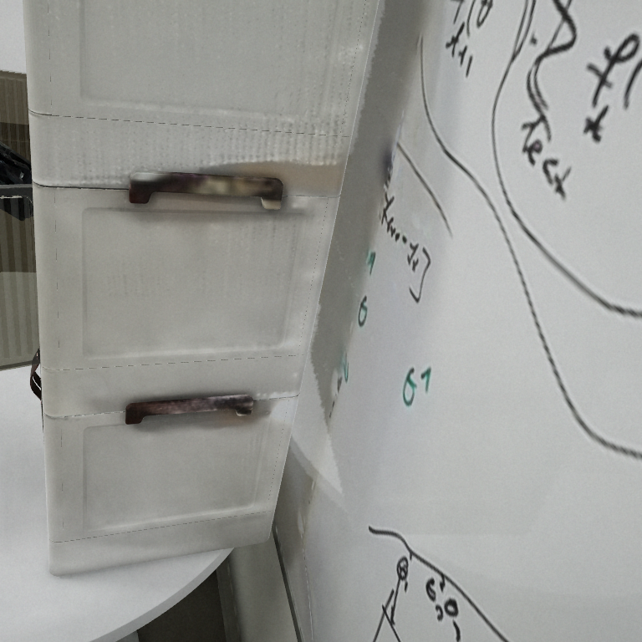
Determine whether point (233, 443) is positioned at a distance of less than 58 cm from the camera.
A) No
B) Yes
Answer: A)
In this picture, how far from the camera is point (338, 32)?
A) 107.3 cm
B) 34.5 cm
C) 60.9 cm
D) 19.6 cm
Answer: C)
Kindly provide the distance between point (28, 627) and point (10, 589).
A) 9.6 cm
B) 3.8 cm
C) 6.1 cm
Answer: C)
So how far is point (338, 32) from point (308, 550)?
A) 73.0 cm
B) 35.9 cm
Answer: A)
